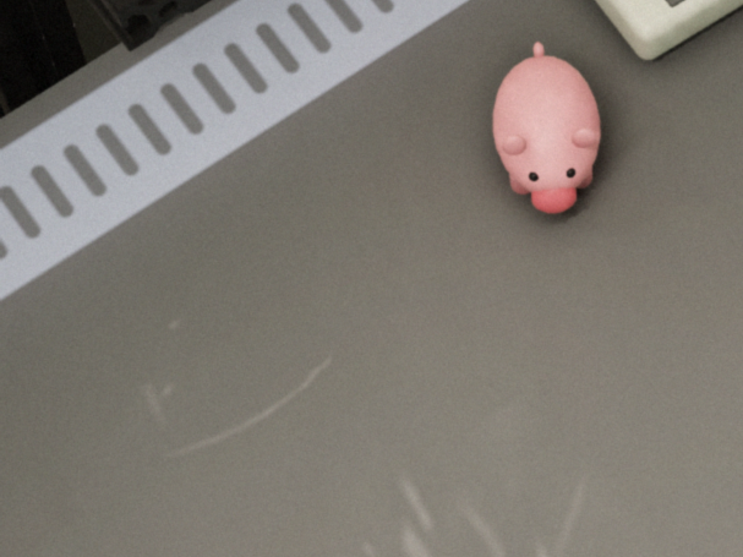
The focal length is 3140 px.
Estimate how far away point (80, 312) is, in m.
0.88
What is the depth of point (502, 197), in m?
0.88
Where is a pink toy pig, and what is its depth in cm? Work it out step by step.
Pixel: (529, 108)
Edges: (510, 179), (584, 80)
Span in pixels = sqrt((584 - 510)^2 + (179 - 80)^2) = 124 px
Real span: about 3.4 cm
Distance = focal length * real span / span in pixels = 3140 * 3.4 / 124 = 86.1 cm
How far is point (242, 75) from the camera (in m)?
0.91
